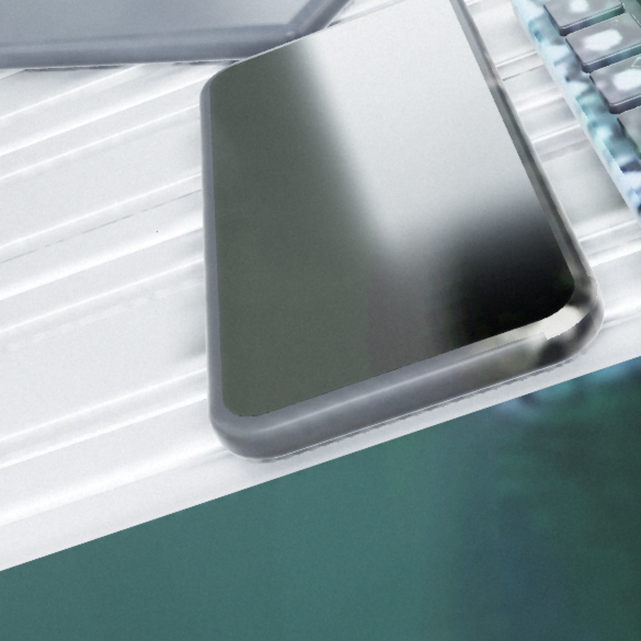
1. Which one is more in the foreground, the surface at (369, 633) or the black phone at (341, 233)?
The surface at (369, 633)
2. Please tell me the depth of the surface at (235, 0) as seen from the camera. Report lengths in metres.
0.364 m
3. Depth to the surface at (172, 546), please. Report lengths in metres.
0.209 m
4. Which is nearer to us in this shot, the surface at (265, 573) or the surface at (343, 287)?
The surface at (265, 573)
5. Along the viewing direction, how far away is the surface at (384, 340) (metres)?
0.220 m
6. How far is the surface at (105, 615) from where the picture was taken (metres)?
0.202 m
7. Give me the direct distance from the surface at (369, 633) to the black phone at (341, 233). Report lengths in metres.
0.095 m
